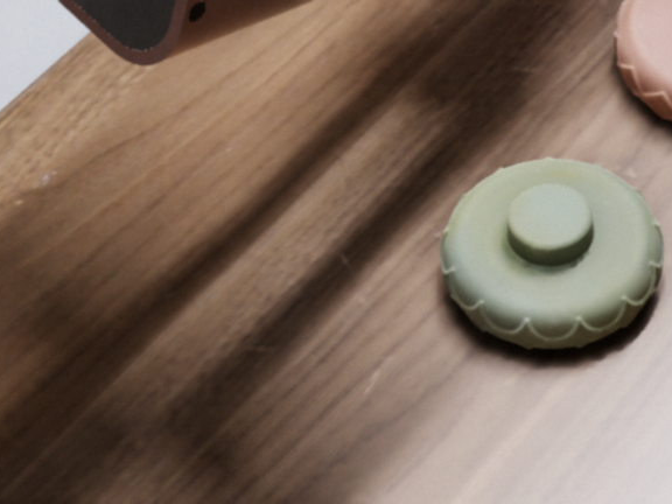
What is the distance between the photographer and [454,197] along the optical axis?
0.640 metres

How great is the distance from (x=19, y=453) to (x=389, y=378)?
0.110 m

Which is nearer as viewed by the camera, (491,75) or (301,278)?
(301,278)

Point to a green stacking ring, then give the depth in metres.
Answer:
(604, 257), 0.597 metres

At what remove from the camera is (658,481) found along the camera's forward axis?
0.570m

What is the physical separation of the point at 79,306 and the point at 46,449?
5.2 cm

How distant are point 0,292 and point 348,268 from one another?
10.9cm

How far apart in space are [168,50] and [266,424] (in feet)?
0.529

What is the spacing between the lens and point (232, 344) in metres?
0.614

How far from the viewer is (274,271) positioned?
630 mm

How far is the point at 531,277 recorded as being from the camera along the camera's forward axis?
59.6 centimetres

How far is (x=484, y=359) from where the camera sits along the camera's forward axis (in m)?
0.601

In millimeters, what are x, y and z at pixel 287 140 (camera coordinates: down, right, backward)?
(-36, -16, -662)

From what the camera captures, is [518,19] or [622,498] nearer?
[622,498]

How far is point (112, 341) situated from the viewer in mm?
620

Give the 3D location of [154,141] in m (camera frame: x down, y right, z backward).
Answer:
(-0.036, -0.059, -0.668)

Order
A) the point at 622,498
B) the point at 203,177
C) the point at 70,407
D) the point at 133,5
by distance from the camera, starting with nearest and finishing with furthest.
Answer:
the point at 133,5, the point at 622,498, the point at 70,407, the point at 203,177

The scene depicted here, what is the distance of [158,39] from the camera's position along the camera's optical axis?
1.537ft
